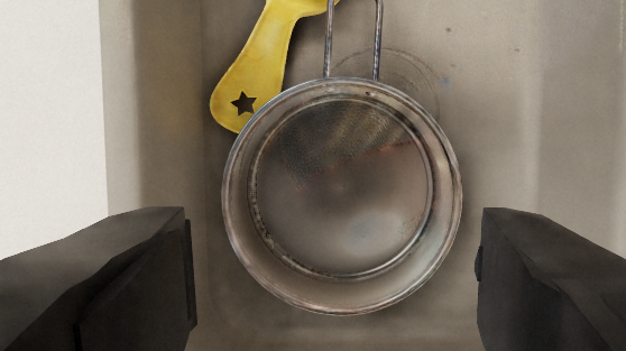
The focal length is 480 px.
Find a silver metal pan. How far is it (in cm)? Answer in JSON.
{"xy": [379, 205], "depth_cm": 22.5}
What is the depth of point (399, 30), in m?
0.223
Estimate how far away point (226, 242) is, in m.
0.226
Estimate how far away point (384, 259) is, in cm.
22.6
